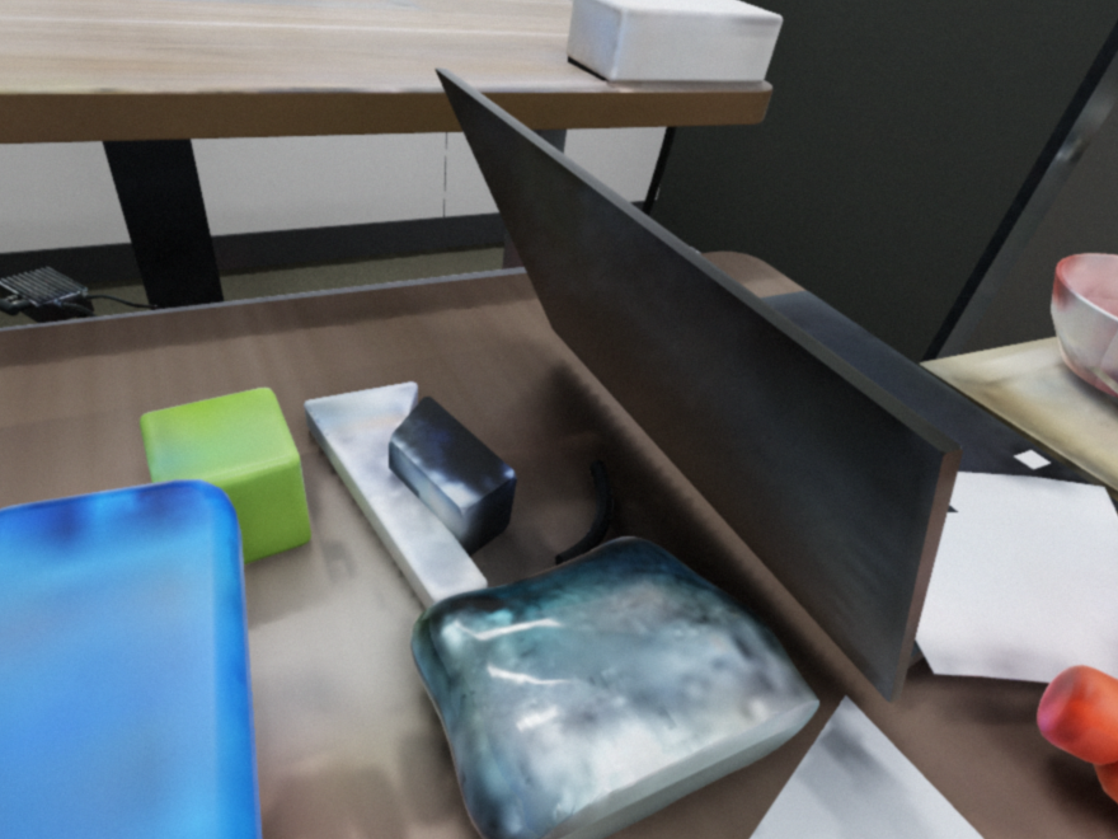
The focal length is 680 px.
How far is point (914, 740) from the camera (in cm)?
25.1
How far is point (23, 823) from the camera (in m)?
0.137
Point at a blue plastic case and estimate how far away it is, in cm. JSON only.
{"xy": [118, 688], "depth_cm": 16.1}
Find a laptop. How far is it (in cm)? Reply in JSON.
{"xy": [789, 439], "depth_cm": 18.3}
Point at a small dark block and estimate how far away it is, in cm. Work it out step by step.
Location: (424, 464)
Edges: (365, 514), (479, 439)
Apparent span = √((479 - 365)² + (514 - 439)²) = 136 px
True span ≈ 6.0 cm
Distance = focal length · true span / apparent span = 680 · 6.0 / 136 = 30.0 cm
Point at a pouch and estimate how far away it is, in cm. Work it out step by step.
Location: (629, 640)
Edges: (451, 755), (748, 606)
Apparent span = √((748 - 451)² + (755 - 606)²) = 332 px
True span ≈ 11.2 cm
Distance = focal length · true span / apparent span = 680 · 11.2 / 332 = 22.9 cm
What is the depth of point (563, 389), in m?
0.397
